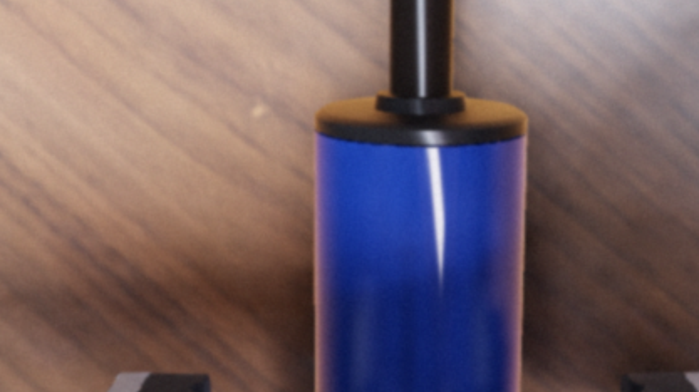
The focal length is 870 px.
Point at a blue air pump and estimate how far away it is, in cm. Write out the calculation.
Position in the image: (458, 310)
Opposite edges: (315, 173), (525, 173)
Size in the image = 525 - 315 = 210 px
True size ~ 3.4 cm
Distance = focal length * true size / size in the image = 870 * 3.4 / 210 = 14.1 cm
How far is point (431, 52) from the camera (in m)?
0.142
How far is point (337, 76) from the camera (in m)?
0.169
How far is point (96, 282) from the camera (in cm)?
18.6
